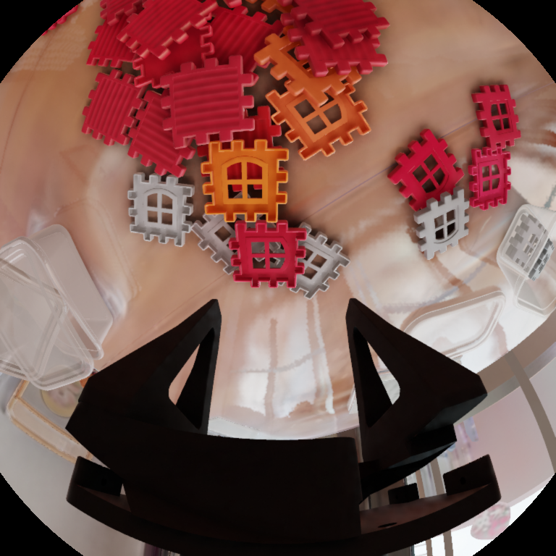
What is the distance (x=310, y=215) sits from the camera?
0.159m

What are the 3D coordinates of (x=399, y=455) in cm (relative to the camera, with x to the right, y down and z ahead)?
(3.8, 5.6, 5.2)

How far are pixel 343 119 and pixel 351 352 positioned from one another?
0.444 feet

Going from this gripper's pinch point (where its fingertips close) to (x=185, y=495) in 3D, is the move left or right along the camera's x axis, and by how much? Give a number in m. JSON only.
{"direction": "left", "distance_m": 0.021}

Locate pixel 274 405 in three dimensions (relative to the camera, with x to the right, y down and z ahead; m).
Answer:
(-0.006, 0.204, 0.336)

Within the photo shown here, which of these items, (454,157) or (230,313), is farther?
(230,313)

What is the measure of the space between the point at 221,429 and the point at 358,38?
608mm

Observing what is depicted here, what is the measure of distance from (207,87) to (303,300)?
17.7 cm

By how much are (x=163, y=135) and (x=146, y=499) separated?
16.9cm

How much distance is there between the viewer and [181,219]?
0.159 m

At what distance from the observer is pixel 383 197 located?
0.149m

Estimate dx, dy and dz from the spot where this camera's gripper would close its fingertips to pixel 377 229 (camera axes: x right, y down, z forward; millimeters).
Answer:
(72, -52, 45)

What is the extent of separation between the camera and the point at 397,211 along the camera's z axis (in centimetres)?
15.4

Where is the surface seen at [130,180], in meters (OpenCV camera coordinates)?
(-0.111, -0.073, 0.142)

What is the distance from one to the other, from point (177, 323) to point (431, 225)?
0.827 ft

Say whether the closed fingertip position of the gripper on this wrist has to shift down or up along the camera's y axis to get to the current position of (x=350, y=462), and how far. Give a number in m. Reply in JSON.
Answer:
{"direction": "down", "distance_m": 0.020}

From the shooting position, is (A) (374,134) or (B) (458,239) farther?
(B) (458,239)

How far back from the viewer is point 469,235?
16.0 cm

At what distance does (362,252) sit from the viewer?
175 mm

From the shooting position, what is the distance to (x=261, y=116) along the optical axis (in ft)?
0.380

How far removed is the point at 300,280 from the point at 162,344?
13.5 centimetres

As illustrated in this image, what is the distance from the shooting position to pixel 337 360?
0.259 meters

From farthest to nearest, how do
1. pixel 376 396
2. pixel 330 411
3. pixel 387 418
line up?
1. pixel 330 411
2. pixel 376 396
3. pixel 387 418

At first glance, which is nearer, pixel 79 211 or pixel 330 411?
pixel 79 211

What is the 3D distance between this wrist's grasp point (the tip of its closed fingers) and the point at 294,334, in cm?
12.1

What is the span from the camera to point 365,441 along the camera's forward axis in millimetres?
81

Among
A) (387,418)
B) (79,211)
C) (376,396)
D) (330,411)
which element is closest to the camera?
(387,418)
